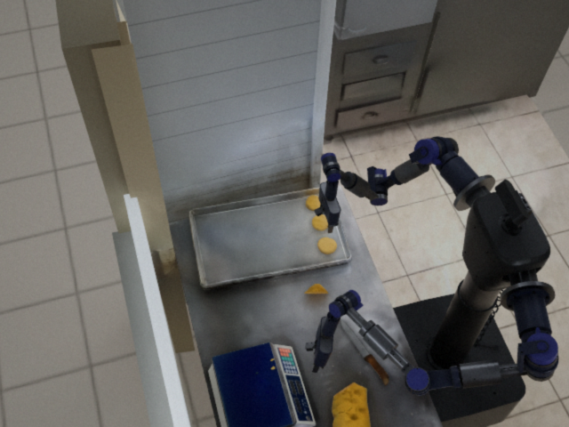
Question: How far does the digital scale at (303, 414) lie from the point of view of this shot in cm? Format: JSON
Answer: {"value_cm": 258}

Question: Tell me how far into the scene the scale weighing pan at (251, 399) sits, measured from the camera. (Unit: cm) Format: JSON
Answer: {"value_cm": 255}

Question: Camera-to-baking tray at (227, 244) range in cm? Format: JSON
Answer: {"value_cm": 302}

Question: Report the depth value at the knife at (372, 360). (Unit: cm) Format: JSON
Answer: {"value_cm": 275}

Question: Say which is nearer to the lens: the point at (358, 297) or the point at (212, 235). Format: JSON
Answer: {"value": "point at (358, 297)"}

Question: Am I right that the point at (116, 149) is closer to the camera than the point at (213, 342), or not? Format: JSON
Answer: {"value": true}

